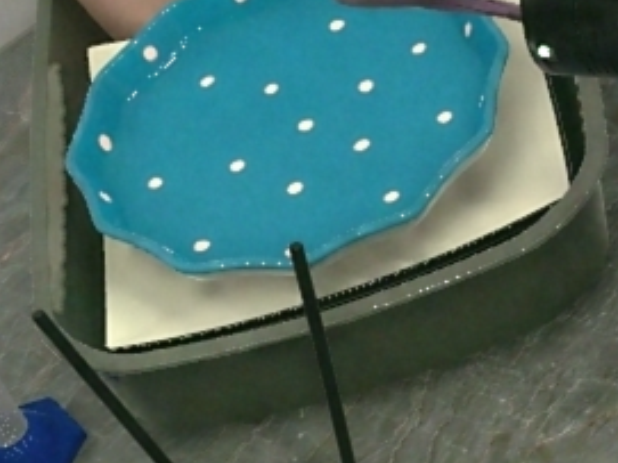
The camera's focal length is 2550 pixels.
**Question:** What's the z-distance of the blue scalloped plate located at 309,112 from the camera (millimetres)? Answer in JSON.
**Answer:** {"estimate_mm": 1133}

**Question:** Where along the depth axis is the clear graduated cylinder located at 39,450, counting from the camera (millimetres)? Answer in JSON.
**Answer:** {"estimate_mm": 1103}

**Question:** how far away is the point at 603,297 from the camera in this shot
(in millimetres) Answer in JSON.
**Answer:** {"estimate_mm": 1064}

**Question:** Depth of the black burner tripod located at 334,400 from the viewer (millimetres)? Answer in JSON.
**Answer:** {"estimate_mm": 998}

**Question:** Give me the range from the camera to the point at 226,176. (in millimetres) Answer in JSON.
**Answer:** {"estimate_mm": 1119}

**Question:** If I'm looking through this camera, how far away is the point at 106,429 (millimetres)? Answer in JSON.
**Answer:** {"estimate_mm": 1115}

**Question:** Is the point at 254,226 nearer than 650 millimetres to the camera or not? Answer in JSON.
**Answer:** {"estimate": false}

